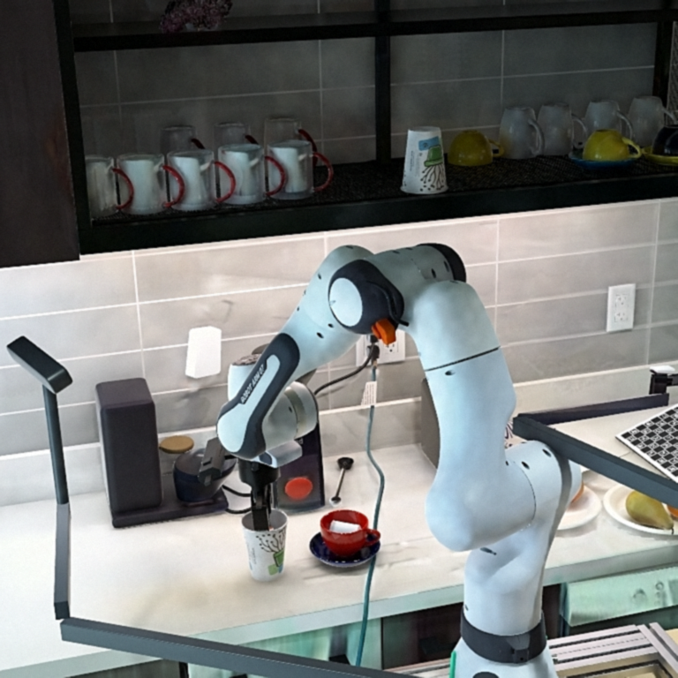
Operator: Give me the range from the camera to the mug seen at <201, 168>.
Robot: 6.4 feet.
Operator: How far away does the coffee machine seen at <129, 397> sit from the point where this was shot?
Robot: 7.3 feet.
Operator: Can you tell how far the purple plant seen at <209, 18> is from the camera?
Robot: 6.2 feet.
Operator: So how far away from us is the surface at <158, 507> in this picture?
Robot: 7.5 feet.
